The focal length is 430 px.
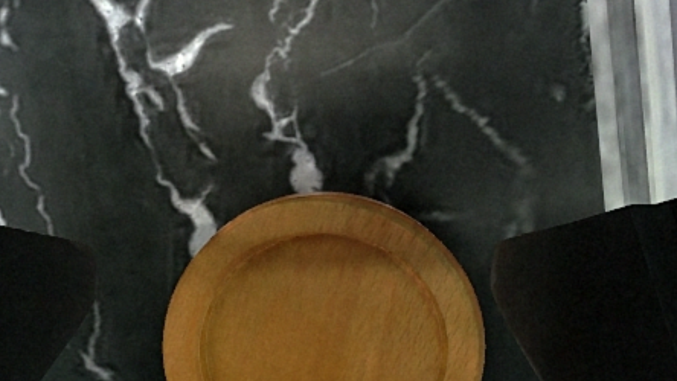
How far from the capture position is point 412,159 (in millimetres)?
123

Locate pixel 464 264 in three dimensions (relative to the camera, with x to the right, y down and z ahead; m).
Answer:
(0.036, 0.021, 0.129)

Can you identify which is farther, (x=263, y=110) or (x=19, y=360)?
(x=263, y=110)

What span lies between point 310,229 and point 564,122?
0.077m

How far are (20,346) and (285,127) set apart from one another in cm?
7.6

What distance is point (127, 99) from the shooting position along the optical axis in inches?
4.53

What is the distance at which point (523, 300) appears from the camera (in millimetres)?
88

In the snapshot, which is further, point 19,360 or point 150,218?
point 150,218

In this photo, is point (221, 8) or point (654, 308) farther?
point (221, 8)

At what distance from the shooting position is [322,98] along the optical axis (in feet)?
0.389

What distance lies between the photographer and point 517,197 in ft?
0.416

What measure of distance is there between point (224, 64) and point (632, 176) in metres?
0.140

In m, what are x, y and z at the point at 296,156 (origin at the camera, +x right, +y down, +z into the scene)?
(-0.012, -0.010, 0.121)

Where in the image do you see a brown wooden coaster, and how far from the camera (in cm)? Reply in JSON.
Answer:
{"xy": [279, 296], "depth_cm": 12.1}

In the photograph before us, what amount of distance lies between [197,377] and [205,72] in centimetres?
8.5

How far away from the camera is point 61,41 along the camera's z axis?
111 mm

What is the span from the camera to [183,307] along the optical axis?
0.117 m

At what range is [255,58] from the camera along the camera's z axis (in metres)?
0.116
